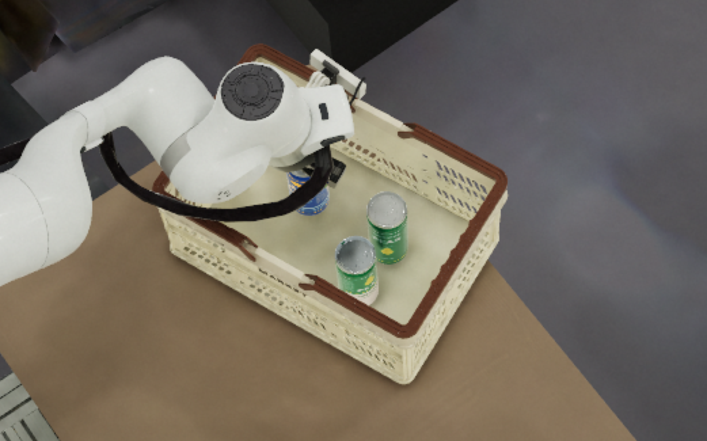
[request] If I'm looking through this camera, how far away is the green drink can at pixel (349,250)? Round it. Reply in plain English.
[reply] Roughly 2.3 metres from the viewpoint.
[request] If I'm looking through this camera, how far away is the spot at pixel (289,426)? Round it. Reply in plain English.
[reply] Roughly 2.3 metres from the viewpoint.
[request] If I'm looking through this camera, how far away is the spot at pixel (611,189)? Round it. Reply in plain English.
[reply] Roughly 3.4 metres from the viewpoint.
[request] If I'm looking through this camera, how far away is the spot at pixel (14,61)? Round it. Reply in plain English.
[reply] Roughly 3.5 metres from the viewpoint.
[request] If I'm looking through this camera, how far away is the spot at pixel (527,217)? Round it. Reply in plain English.
[reply] Roughly 3.4 metres from the viewpoint.
[request] If I'm looking through this camera, how far away is the spot at pixel (656,38)? Round it. Reply in plain English.
[reply] Roughly 3.5 metres from the viewpoint.
[request] Can you tell if the spot at pixel (6,194) is more than 4 metres away from the camera? Return a boolean.
[reply] false
